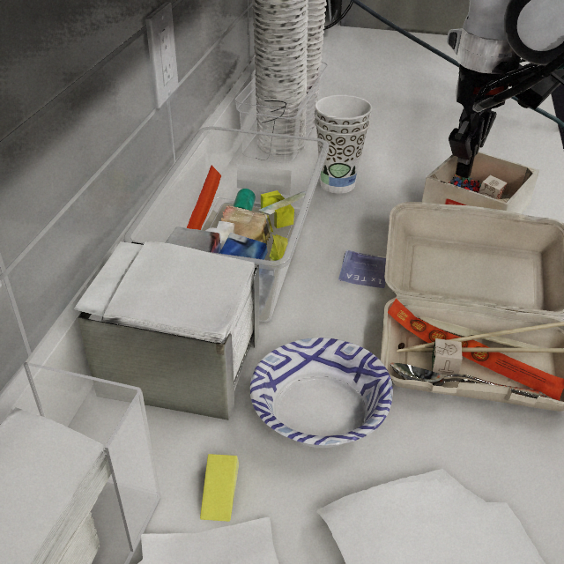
Query: Can you tell how far the orange chopstick sleeve located at column 541, row 378 is from the camera, in cm? Roughly is fine.
Result: ~76 cm.
Query: How far from the camera would you say the napkins located at column 215, row 289 is, in cm? Roughly is fine.
Result: ~69 cm.
Query: How far does the orange chopstick sleeve located at column 541, row 378 sit from the letter block located at column 442, row 362, in cm? Roughly is fine.
Result: ~11 cm.
Query: Ranking the point at column 225, row 220 and the point at column 424, row 393 by distance from the camera, which comes out farther?
Result: The point at column 225, row 220.
Query: farther from camera: the blue patterned paper bowl located at column 329, row 401 than the point at column 462, row 248?
Result: No.
